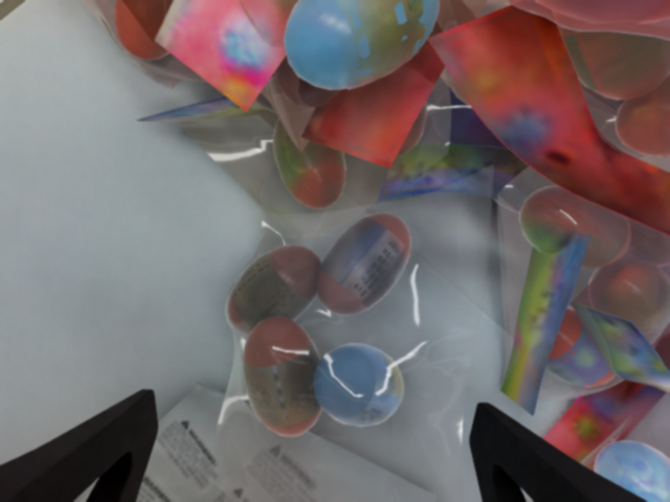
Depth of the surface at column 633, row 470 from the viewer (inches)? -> Approximately 5.8 inches.
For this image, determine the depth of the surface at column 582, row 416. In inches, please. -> The surface at column 582, row 416 sits about 7.1 inches away.
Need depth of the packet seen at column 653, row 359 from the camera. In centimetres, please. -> Estimated at 14.3 centimetres.
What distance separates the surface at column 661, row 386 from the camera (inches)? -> Depth: 6.5 inches.
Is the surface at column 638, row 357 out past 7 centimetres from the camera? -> yes
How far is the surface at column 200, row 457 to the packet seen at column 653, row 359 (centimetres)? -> They're about 16.7 centimetres apart.
